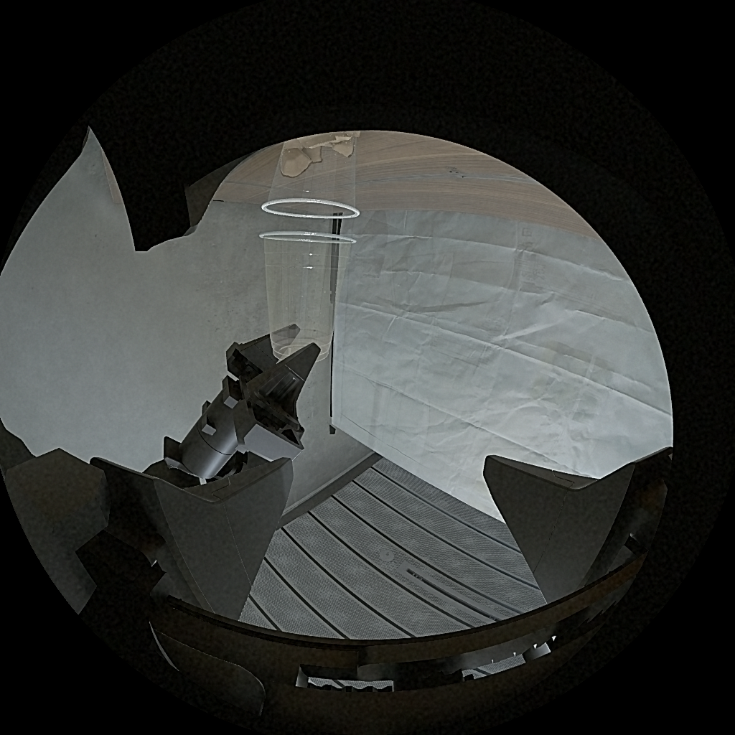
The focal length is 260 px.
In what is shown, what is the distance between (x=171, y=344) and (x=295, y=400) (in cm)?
67.3

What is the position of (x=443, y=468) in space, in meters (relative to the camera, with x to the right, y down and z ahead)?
(0.252, 0.336, 0.806)

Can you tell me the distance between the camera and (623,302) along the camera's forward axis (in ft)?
1.200

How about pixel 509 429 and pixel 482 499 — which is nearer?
pixel 509 429

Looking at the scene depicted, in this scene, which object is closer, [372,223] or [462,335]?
[462,335]

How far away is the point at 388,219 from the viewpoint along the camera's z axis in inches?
28.48

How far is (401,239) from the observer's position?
0.714 metres

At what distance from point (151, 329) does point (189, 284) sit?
0.177m

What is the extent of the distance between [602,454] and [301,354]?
0.729 metres

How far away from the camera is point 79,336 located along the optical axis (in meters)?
0.389

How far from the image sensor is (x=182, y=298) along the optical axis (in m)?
0.623

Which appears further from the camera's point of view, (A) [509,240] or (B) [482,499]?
(B) [482,499]

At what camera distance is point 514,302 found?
0.553m

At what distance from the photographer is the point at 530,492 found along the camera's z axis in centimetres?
7.0

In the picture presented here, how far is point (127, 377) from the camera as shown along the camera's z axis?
54.5 centimetres

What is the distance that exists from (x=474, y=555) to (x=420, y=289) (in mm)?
1463

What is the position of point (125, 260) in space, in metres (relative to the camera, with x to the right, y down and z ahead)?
(-0.639, -0.281, 0.440)
